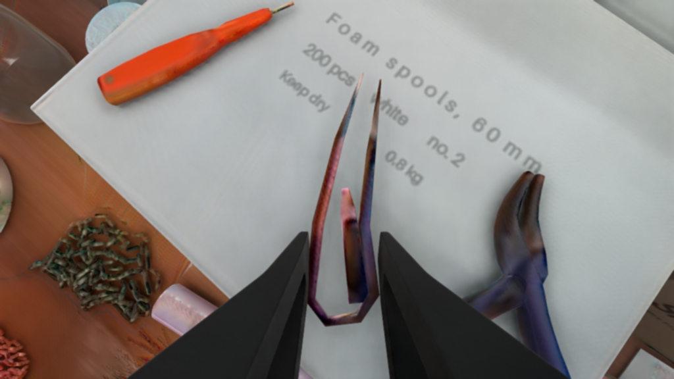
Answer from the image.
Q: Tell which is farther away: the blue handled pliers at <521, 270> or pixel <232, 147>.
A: pixel <232, 147>
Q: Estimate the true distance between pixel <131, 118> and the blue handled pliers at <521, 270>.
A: about 20.2 centimetres
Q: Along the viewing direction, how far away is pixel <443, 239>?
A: about 15.2 centimetres
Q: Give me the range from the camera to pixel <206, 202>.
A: about 15.6 centimetres
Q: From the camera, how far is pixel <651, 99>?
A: about 16.5 centimetres
